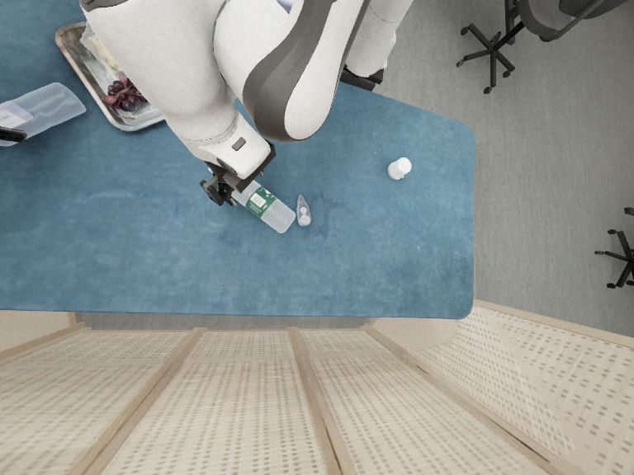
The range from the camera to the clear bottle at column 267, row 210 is 46.1 centimetres.
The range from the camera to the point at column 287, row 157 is 55.1 centimetres.
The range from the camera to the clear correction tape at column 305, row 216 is 53.4 centimetres.
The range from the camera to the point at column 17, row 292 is 38.5 centimetres.
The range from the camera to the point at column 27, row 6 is 43.2 centimetres.
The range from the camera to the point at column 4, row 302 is 37.9 centimetres.
